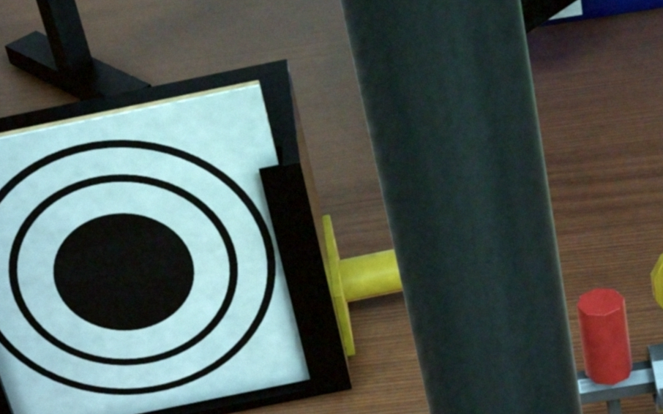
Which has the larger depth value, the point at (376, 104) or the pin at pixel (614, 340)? the pin at pixel (614, 340)
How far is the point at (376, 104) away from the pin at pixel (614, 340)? 0.250 meters
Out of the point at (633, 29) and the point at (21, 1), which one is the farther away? the point at (21, 1)
